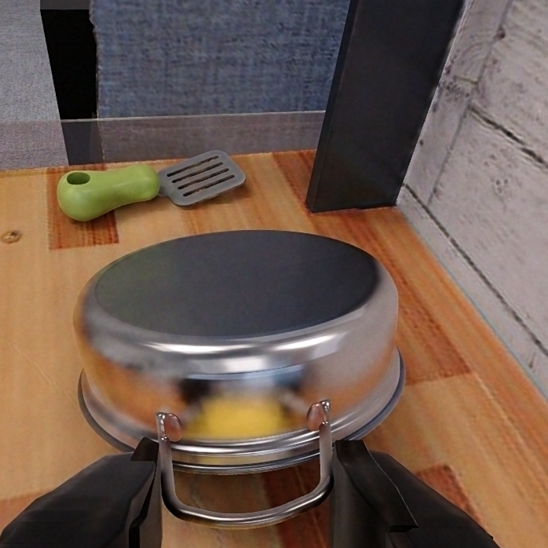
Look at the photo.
How much up-down offset separates the spatula at pixel <76, 191> from the TCP's approach line in the tool frame? Answer in a sentence.
In the gripper's frame, the spatula at pixel <76, 191> sits relative to its pointing line, up or down, at 0.077 m up.
Left or right: which way must the jaws travel to line up with the spatula at pixel <76, 191>? Answer in a sentence.
Relative to the end effector, the spatula at pixel <76, 191> falls on the left.
The spatula at pixel <76, 191> — how far ahead of the fingertips along the approach axis? Answer in a sentence.
Along where the gripper points, the separation between its tips and the spatula at pixel <76, 191> is 0.125 m.
